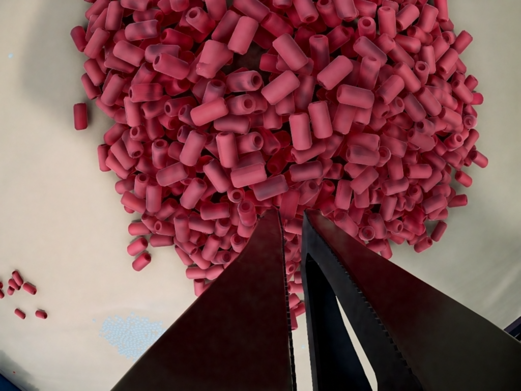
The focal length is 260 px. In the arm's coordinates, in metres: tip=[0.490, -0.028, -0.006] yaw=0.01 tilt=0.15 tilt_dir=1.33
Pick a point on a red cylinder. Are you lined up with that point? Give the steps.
Red cylinder: pixel (403, 22)
Where the gripper would land: (287, 218)
Error right in the picture ~ 0.038 m
Error up in the picture ~ 0.068 m
Picture right, in the arm's axes = (cos(yaw), sin(yaw)) = (cos(0.01), sin(0.01)) = (1.000, 0.010)
Picture up, in the arm's axes = (-sin(yaw), cos(yaw)) = (-0.010, 1.000)
Move = error right * picture right + error up * picture up = 0.038 * (1.000, 0.010) + 0.068 * (-0.010, 1.000) = (0.037, 0.068) m
Target = tip + move = (0.490, -0.028) + (0.037, 0.068) = (0.527, 0.040) m
Length of the move = sqrt(0.037**2 + 0.068**2) = 0.077 m
Lined up (within 0.02 m)? 0.077 >= 0.02, so no
